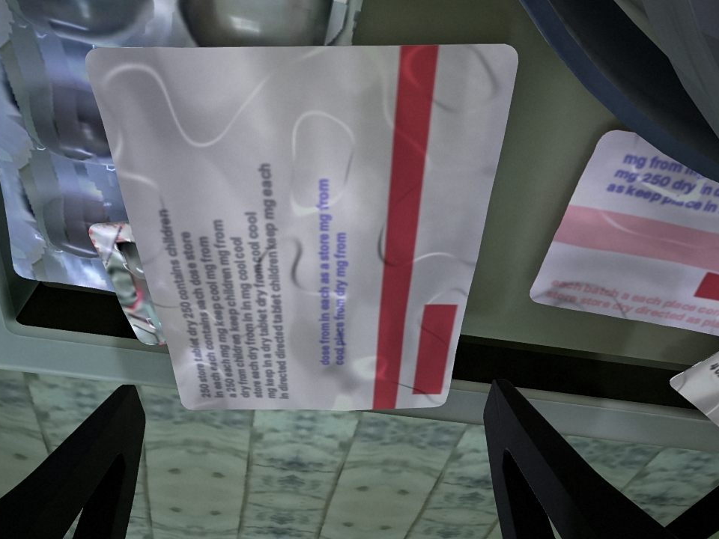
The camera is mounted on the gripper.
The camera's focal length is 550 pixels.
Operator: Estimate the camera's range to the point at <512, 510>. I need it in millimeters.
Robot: ~116 mm.
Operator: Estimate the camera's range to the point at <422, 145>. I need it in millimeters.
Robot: ~96 mm.
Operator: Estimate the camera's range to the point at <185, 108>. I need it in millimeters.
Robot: ~90 mm.
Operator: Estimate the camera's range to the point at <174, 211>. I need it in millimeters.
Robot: ~102 mm.
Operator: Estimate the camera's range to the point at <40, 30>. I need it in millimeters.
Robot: ~92 mm.
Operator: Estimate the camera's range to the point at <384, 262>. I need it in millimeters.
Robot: ~112 mm.
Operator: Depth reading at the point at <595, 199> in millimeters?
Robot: ~117 mm.
